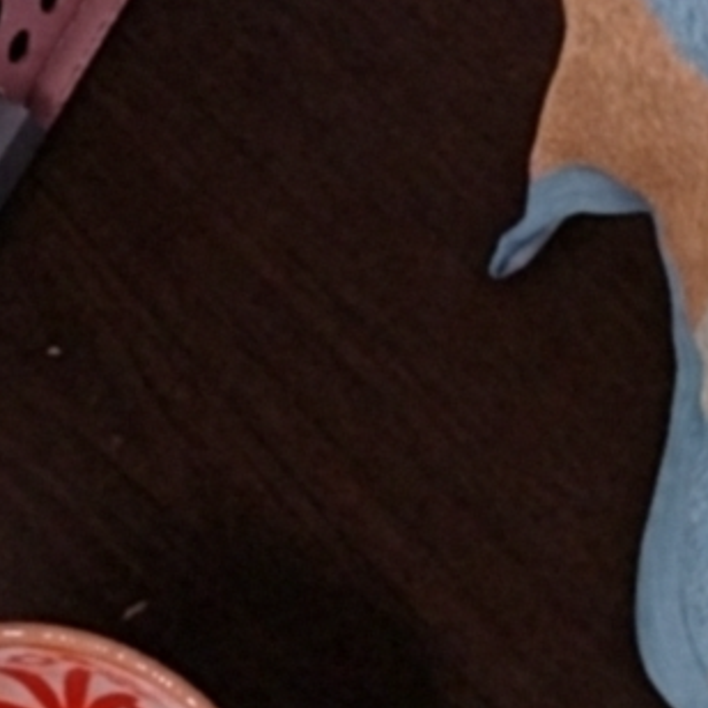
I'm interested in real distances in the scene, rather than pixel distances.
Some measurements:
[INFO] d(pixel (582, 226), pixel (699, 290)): 5.9 centimetres.
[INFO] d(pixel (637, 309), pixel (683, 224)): 5.2 centimetres.
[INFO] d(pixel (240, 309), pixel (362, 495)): 5.4 centimetres.
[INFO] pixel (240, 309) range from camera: 32.4 centimetres.
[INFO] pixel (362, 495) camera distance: 31.0 centimetres.
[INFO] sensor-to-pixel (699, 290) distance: 26.4 centimetres.
